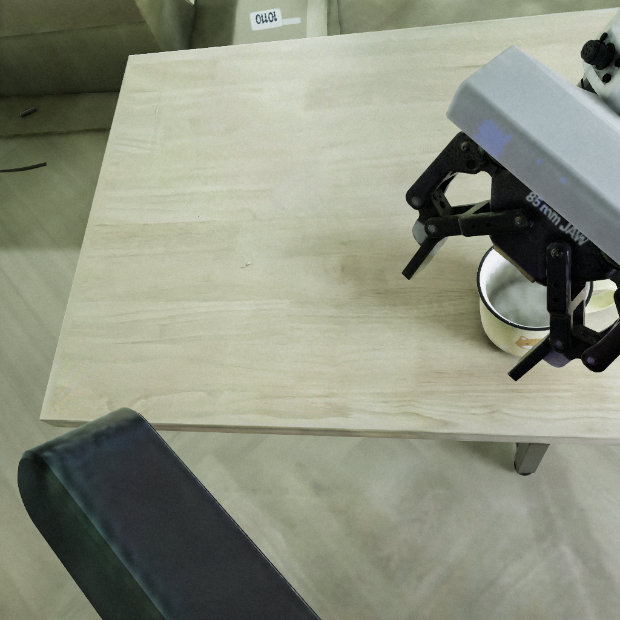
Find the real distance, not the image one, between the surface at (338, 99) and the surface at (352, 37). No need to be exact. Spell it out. Ten centimetres
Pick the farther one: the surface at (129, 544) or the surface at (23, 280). The surface at (23, 280)
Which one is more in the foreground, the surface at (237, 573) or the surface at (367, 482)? The surface at (237, 573)
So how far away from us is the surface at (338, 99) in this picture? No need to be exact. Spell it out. Eighty-two centimetres
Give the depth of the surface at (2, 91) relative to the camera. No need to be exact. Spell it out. One hundred ninety-three centimetres
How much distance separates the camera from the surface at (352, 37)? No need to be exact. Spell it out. Eighty-six centimetres
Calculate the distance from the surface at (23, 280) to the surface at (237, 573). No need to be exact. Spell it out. One hundred sixty-seven centimetres
